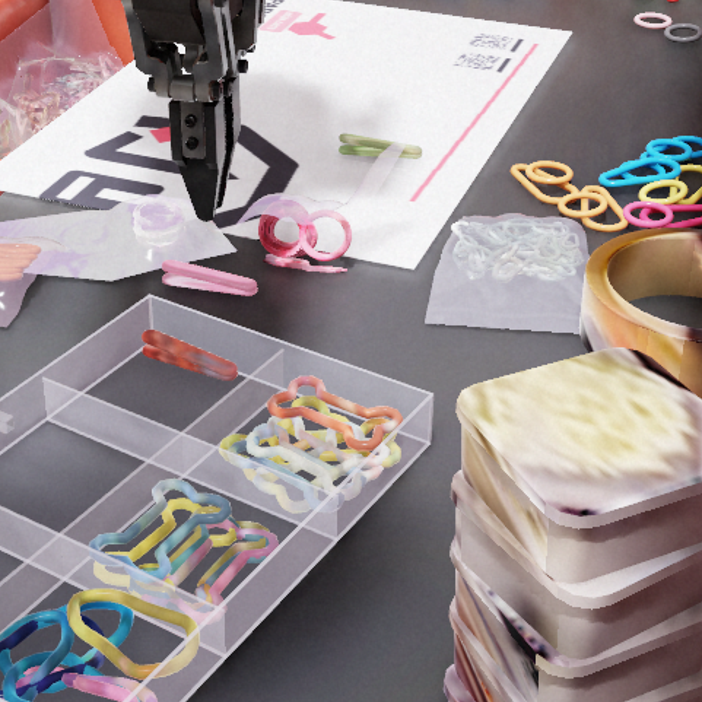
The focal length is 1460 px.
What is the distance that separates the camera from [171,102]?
1.956 feet

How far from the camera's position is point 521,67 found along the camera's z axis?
88.4 cm

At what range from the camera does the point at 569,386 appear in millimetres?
359

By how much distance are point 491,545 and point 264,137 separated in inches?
18.67

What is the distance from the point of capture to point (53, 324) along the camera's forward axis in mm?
632

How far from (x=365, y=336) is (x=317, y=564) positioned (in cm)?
14.9

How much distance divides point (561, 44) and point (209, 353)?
1.374ft

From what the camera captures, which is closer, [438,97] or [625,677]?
[625,677]

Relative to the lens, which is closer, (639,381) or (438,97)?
(639,381)

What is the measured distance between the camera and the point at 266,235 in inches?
26.35

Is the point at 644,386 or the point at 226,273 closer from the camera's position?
the point at 644,386

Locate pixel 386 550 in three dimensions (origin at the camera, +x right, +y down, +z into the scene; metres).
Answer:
(0.012, 0.070, 0.512)

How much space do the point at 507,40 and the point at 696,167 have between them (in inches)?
7.94

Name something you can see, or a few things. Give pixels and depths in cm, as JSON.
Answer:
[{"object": "hair clip", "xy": [190, 272], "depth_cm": 65.6}]

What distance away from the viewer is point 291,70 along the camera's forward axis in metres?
0.875

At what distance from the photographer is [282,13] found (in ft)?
3.142

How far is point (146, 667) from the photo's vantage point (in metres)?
0.441

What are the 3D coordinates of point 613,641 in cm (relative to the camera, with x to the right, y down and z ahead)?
(6.1, 6.8, 34.6)
